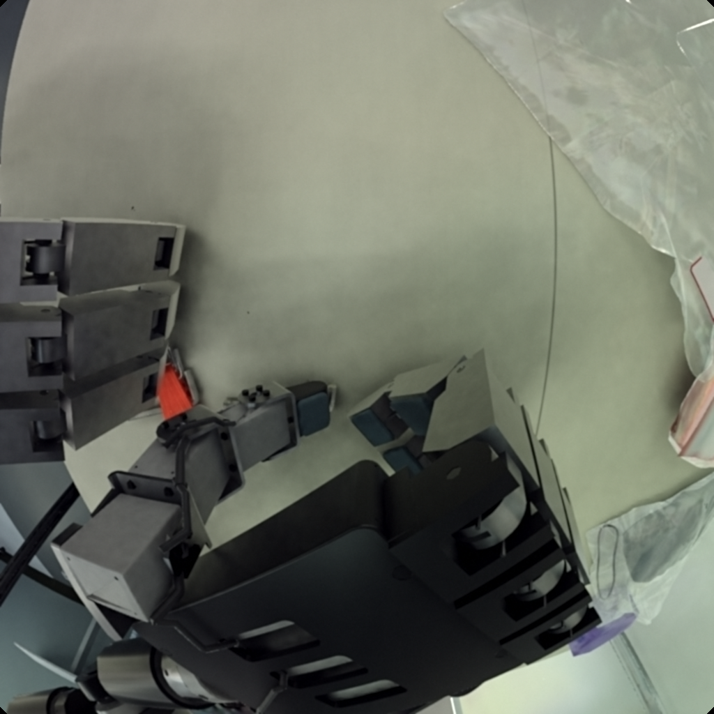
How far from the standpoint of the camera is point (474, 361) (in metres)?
0.123

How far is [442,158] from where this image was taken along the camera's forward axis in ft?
0.536

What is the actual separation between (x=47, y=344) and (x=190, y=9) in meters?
0.215

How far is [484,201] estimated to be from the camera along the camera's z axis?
0.565ft

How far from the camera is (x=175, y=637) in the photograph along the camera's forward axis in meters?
0.084

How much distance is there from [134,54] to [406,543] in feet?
0.929

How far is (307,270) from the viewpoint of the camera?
0.597 ft

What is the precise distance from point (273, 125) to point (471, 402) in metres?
0.168

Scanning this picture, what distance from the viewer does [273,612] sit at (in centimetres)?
7.7

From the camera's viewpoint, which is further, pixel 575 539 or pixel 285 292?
pixel 285 292

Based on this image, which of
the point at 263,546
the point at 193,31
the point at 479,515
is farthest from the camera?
the point at 193,31

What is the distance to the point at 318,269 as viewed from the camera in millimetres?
182

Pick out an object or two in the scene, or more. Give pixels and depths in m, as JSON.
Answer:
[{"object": "clear plastic bag", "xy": [620, 579], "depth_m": 0.258}]

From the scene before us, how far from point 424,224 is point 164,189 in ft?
0.494

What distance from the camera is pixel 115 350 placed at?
0.398 ft

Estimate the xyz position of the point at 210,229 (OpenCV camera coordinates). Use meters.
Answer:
(-0.081, -0.071, 0.171)

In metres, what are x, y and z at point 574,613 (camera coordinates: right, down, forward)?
(0.070, 0.082, 0.073)

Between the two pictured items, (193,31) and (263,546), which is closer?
(263,546)
